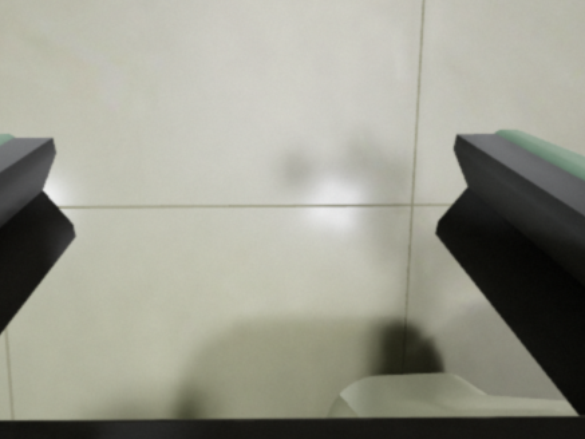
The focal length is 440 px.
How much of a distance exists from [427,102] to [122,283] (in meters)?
0.54

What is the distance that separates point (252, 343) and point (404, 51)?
499 mm

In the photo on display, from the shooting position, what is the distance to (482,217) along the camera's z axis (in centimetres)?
8.3

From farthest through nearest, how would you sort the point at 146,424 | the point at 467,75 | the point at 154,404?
1. the point at 467,75
2. the point at 154,404
3. the point at 146,424

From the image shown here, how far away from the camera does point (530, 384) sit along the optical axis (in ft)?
2.71

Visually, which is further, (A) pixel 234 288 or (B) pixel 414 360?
(B) pixel 414 360

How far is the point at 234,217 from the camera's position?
63.2 cm

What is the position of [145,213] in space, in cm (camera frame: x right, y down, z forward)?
(-20.6, -0.7, 59.3)

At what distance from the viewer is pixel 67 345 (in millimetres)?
574

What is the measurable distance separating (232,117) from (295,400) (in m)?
0.45

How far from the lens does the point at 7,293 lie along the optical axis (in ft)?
0.21

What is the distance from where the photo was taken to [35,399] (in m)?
0.57

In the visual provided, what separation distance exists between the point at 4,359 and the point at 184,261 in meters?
0.27

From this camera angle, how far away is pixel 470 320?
773mm

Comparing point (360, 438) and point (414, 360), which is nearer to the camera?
point (360, 438)

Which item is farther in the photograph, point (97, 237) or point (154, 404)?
point (154, 404)

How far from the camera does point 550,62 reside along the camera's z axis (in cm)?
77.4

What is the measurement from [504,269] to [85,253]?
0.59 metres

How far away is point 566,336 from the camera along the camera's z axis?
2.29 inches

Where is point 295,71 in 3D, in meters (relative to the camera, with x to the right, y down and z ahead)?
(0.001, -0.210, 0.643)

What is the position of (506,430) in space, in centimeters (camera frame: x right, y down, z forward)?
(1.2, 1.2, 2.4)

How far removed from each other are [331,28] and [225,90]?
0.18 m

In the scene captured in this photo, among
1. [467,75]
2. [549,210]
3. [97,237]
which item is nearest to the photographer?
[549,210]
